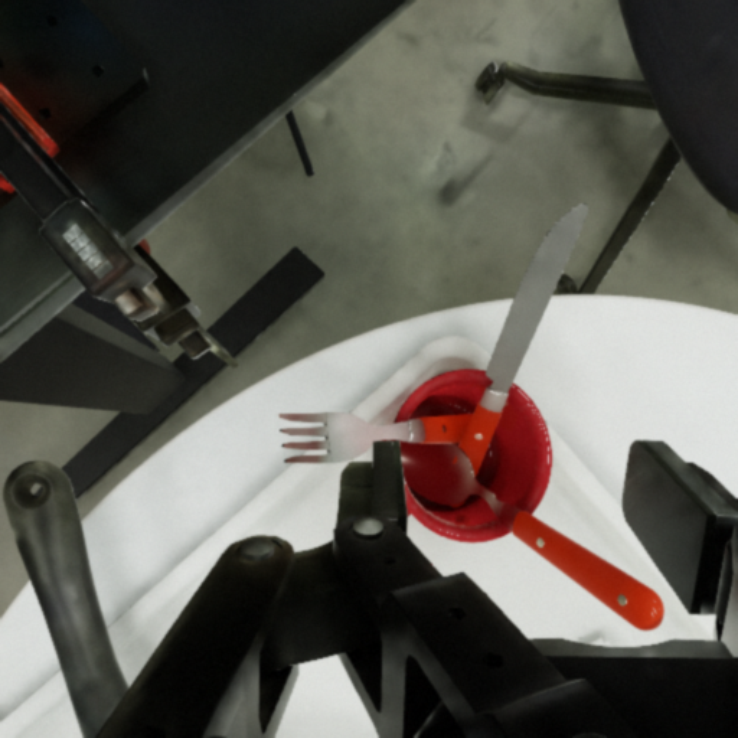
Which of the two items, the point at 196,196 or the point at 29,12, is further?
the point at 196,196

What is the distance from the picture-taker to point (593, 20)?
1289mm

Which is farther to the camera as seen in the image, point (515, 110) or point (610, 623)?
point (515, 110)

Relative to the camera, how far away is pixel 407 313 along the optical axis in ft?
3.926

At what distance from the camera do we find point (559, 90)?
114.6cm

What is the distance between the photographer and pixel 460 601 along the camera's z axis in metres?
0.091

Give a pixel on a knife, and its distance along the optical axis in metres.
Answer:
(547, 254), 0.312 metres

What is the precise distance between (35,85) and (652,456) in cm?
24.7

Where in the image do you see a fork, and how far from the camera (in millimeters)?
[349,436], 326 millimeters

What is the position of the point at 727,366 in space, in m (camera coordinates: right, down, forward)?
(0.251, -0.002, 0.473)

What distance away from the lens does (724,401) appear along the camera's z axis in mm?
470

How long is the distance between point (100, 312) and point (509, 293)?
0.692 metres

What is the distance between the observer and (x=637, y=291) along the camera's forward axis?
1245mm

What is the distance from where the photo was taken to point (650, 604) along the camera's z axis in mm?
275

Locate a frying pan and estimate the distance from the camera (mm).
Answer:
(101, 673), 337 mm

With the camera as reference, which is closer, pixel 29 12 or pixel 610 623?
pixel 29 12

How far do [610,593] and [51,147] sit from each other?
0.286 metres

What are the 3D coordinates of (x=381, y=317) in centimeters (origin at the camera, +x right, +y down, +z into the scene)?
(2.2, -9.0, 119.1)

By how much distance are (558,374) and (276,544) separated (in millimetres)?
375

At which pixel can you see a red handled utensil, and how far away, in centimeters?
(636,610), 28.0 centimeters

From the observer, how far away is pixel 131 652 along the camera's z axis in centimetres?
40.7
